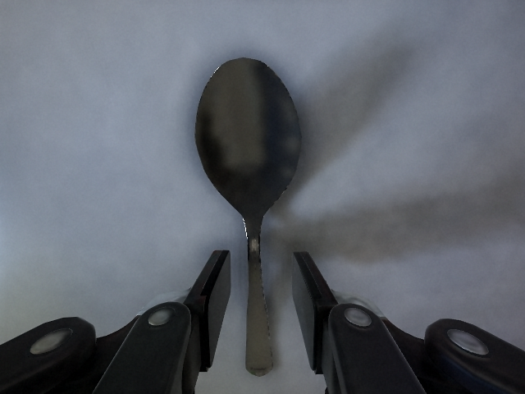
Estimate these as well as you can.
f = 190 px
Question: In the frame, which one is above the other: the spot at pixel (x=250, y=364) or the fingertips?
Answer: The fingertips.

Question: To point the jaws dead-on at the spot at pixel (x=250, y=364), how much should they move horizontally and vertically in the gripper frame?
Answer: Left 0.007 metres, down 0.071 metres.

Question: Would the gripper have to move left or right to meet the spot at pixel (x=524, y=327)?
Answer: Right.

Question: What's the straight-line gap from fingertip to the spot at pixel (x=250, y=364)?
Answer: 0.075 metres.

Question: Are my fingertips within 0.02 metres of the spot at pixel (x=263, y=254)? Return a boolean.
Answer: True

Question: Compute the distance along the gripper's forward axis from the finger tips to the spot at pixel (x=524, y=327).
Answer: 0.018 metres.

